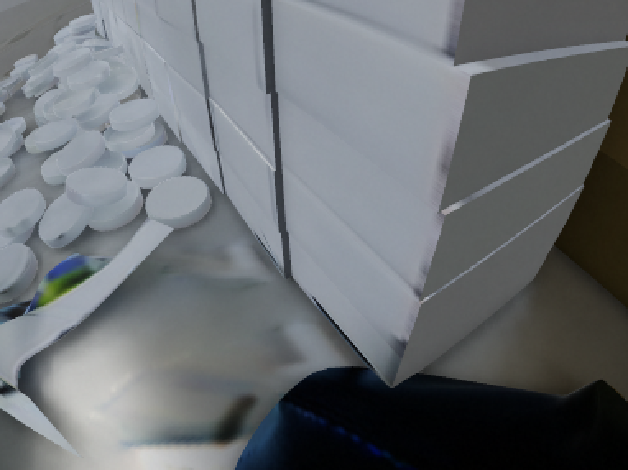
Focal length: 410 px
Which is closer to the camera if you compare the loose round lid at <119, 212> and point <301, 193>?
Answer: point <301, 193>
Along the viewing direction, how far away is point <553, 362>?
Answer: approx. 8.3 inches
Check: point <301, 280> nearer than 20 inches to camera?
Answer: yep
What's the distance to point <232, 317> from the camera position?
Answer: approx. 9.4 inches
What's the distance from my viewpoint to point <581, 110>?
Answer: approx. 5.3 inches
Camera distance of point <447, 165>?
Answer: approx. 4.0 inches
